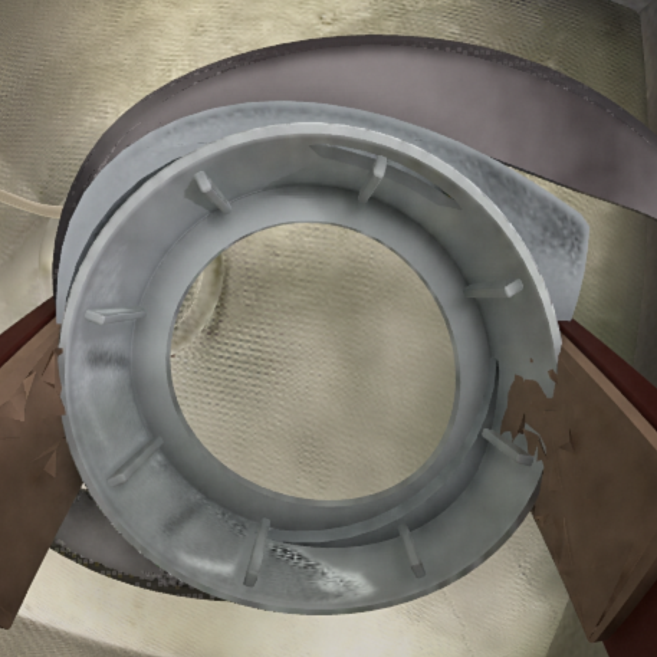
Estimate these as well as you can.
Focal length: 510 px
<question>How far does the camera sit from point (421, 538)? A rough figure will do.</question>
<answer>Maybe 7 centimetres.</answer>
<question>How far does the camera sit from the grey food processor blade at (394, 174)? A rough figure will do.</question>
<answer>Maybe 6 centimetres.</answer>
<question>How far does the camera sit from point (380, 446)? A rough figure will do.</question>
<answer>Maybe 22 centimetres.</answer>
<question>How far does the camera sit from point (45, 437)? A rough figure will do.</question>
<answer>Maybe 5 centimetres.</answer>
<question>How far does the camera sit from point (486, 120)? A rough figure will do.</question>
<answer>Maybe 6 centimetres.</answer>
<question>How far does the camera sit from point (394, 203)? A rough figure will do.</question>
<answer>Maybe 7 centimetres.</answer>
